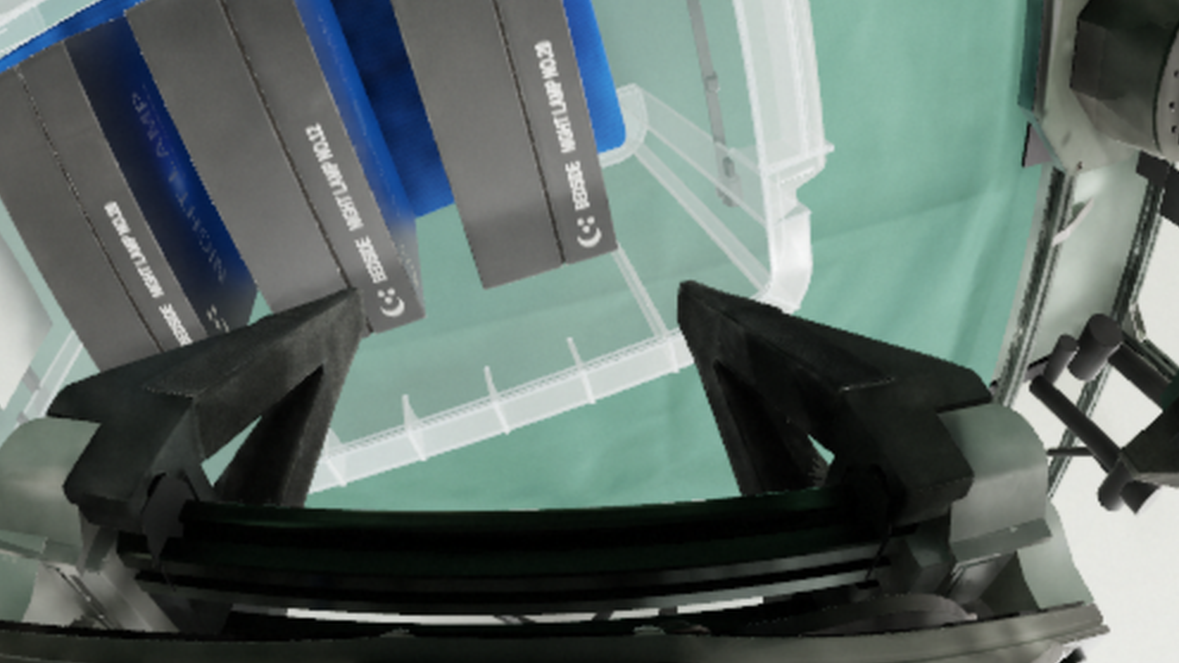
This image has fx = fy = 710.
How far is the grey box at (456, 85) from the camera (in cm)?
22.5
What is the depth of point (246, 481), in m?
0.127
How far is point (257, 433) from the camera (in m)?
0.137
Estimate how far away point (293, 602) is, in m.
0.083
